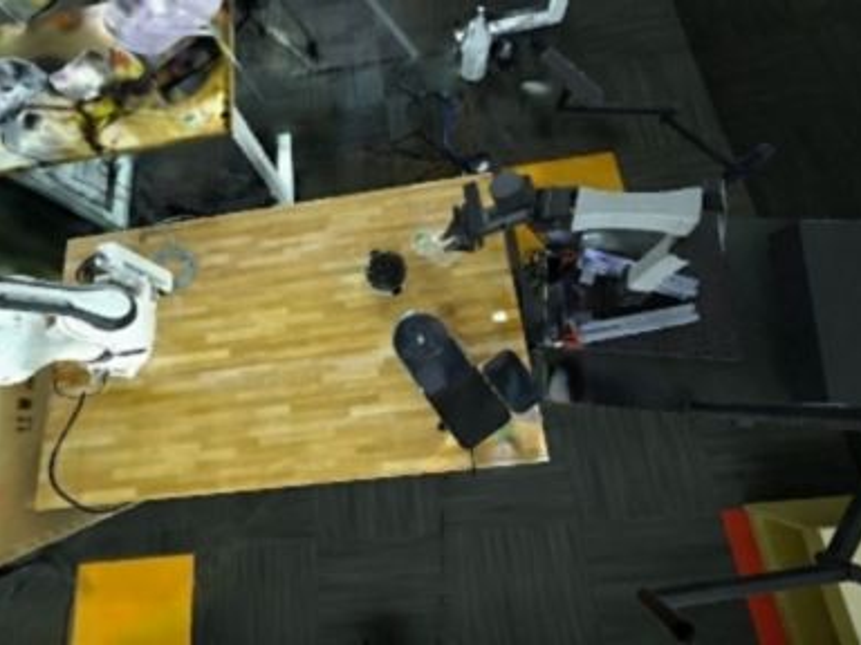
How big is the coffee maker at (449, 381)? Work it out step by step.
True size ~ 30.2 cm
Endpoints: (400, 315), (490, 435)
Size in the image = sqrt((490 - 400)**2 + (435 - 315)**2) = 150 px
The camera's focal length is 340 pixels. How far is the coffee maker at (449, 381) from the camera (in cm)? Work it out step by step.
Distance from the camera = focal length * true size / size in the image = 340 * 30.2 / 150 = 68.5 cm
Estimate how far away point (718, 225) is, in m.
0.53
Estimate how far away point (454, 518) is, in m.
1.57
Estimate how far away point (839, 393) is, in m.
0.80
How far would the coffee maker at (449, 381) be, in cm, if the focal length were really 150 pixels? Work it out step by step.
Distance from the camera = focal length * true size / size in the image = 150 * 30.2 / 150 = 30.2 cm
